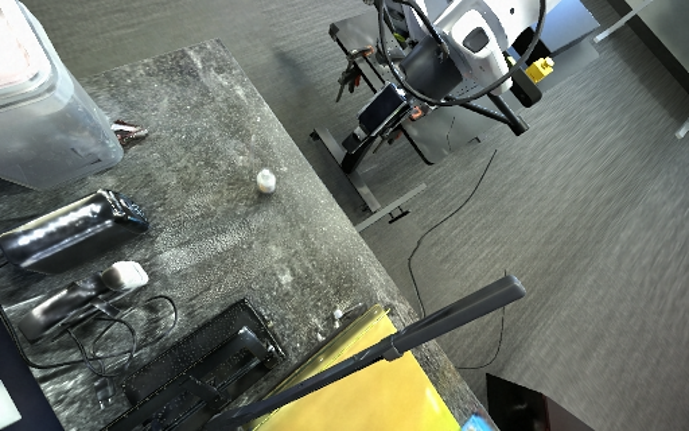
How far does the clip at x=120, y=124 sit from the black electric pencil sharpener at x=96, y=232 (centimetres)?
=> 25.4
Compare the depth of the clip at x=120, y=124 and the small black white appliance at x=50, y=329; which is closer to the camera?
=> small black white appliance
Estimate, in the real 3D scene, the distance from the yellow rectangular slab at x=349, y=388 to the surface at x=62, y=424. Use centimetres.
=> 47.1
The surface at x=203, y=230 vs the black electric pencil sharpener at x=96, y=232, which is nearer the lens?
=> black electric pencil sharpener at x=96, y=232
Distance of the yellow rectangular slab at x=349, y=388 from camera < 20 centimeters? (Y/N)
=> N
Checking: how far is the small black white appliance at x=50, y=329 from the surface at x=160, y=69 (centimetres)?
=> 56.9
